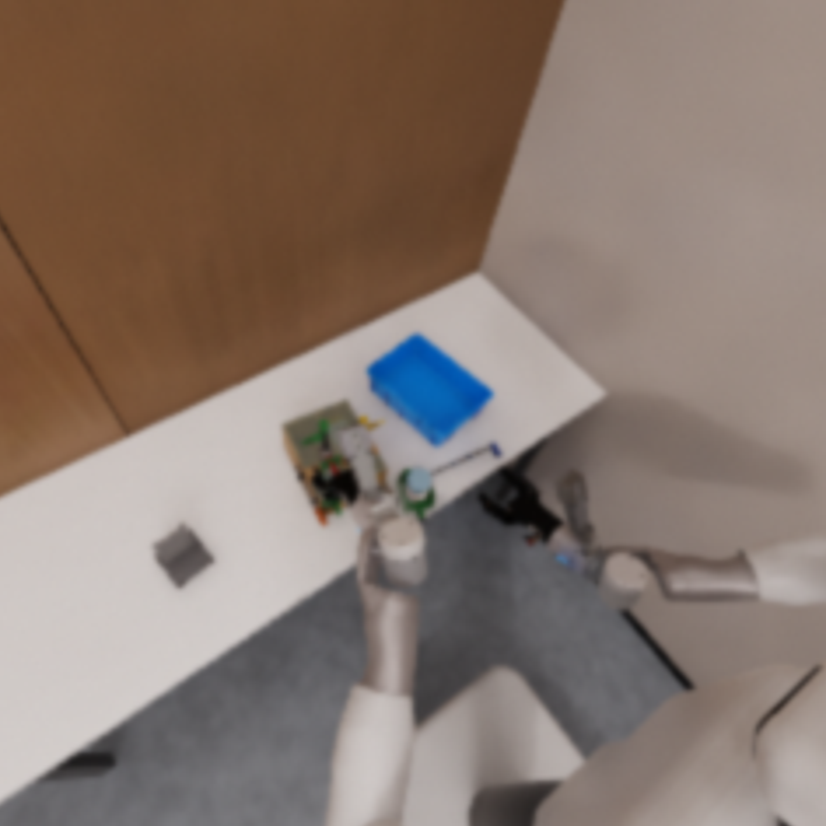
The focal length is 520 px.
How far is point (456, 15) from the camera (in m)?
0.841
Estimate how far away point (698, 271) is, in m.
0.951
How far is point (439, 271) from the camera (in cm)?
135.8
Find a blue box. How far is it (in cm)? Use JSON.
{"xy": [411, 376], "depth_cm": 125.1}
